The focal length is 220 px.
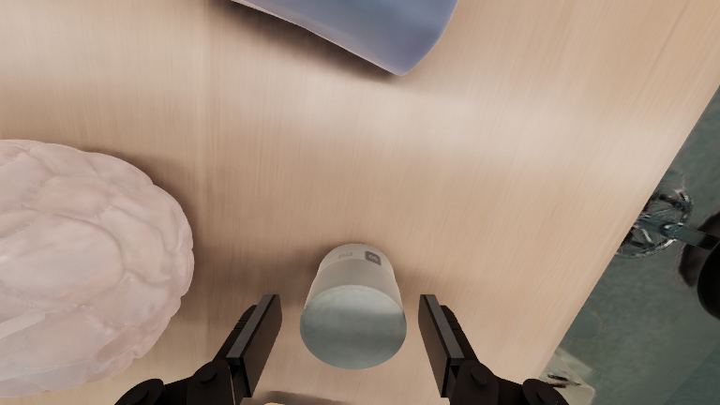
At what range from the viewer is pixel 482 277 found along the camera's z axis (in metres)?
0.15

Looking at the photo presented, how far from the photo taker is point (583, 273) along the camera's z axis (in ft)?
0.48

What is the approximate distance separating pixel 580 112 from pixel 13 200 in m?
0.25

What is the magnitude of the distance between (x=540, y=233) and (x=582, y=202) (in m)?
0.03

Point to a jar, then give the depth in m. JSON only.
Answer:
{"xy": [346, 254], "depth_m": 0.128}

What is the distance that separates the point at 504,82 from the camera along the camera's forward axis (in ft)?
0.38

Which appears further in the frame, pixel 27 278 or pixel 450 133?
pixel 450 133

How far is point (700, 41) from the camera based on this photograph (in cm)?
10.8

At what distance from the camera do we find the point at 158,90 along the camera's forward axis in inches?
4.64

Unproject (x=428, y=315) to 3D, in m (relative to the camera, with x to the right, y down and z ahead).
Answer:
(0.033, 0.054, 0.104)

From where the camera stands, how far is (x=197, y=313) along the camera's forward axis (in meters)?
0.16

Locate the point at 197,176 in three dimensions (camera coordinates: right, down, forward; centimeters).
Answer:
(-9.8, -1.6, 13.2)

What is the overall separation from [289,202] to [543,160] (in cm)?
15.3

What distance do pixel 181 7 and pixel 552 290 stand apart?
0.906 ft

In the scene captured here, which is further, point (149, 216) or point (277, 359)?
point (277, 359)

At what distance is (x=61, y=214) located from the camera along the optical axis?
81 millimetres

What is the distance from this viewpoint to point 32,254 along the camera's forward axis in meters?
0.07
